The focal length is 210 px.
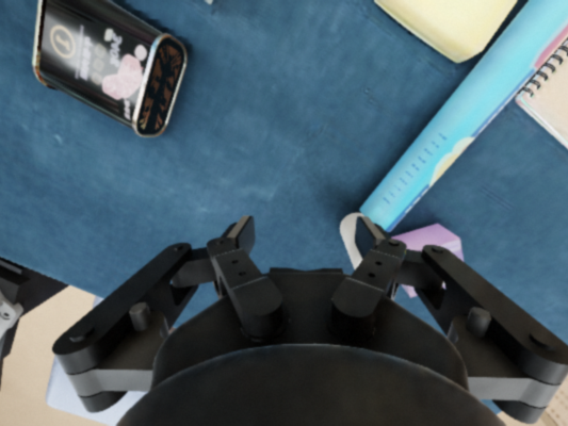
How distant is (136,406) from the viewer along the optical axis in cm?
3.2

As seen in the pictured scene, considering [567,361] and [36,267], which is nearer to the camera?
[567,361]

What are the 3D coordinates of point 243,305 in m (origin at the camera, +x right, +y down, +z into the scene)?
(-0.011, 0.026, 0.060)

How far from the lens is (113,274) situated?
1.128ft

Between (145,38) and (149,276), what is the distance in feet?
0.686

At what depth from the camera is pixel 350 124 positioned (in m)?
0.239

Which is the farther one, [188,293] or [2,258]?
[2,258]

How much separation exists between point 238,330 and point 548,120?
363 mm

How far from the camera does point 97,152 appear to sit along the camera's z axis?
27.9cm

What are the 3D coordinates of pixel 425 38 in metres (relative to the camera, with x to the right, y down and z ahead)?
(0.136, -0.165, 0.192)

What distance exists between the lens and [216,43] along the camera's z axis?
0.742 feet

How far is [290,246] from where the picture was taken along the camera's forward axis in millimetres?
301

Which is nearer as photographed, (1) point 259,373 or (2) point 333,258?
(1) point 259,373

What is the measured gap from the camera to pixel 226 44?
0.740ft

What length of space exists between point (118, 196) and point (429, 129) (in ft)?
1.254

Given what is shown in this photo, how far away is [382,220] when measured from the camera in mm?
229

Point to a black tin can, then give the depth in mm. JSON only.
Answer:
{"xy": [98, 48], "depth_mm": 195}

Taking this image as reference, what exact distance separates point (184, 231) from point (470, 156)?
378mm
